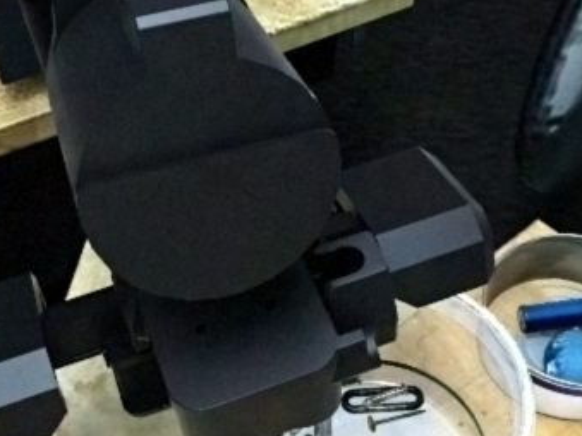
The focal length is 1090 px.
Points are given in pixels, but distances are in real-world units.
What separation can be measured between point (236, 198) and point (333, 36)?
2.787 ft

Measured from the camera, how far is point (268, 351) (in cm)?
29.1

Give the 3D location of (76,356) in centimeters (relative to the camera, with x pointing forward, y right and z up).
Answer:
(36.2, -7.1, -4.6)

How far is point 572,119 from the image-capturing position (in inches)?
46.58

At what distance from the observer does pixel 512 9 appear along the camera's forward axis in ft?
6.900

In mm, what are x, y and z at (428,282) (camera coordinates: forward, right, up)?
(355, 45, -21)

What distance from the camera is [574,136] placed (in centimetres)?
123.0

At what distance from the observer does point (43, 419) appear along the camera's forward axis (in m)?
0.336

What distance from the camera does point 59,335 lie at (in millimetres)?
354

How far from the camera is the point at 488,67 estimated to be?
6.560 feet

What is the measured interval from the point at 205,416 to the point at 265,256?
62mm

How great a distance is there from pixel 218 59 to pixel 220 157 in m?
0.021

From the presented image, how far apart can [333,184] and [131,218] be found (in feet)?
0.146

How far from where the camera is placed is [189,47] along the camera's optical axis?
0.215 metres
